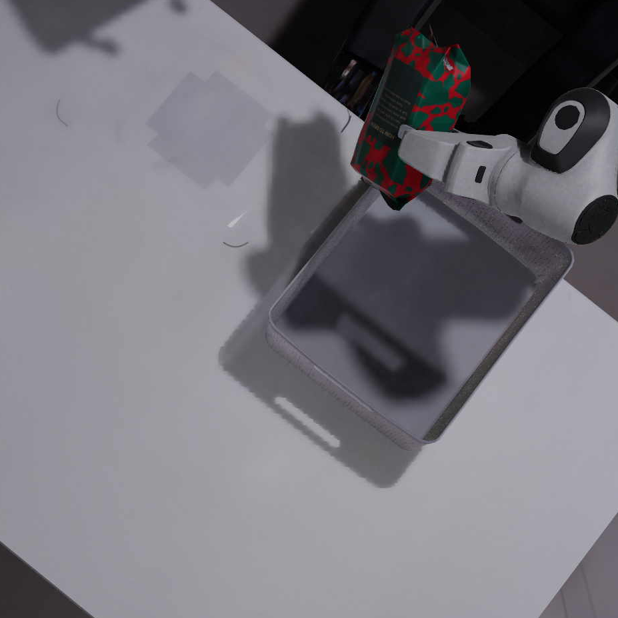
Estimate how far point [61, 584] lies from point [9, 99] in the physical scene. approx 0.67 metres
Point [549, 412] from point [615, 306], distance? approx 0.89 metres
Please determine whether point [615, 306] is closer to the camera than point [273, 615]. No
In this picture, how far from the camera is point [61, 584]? It's roughly 2.77 metres from the lens.
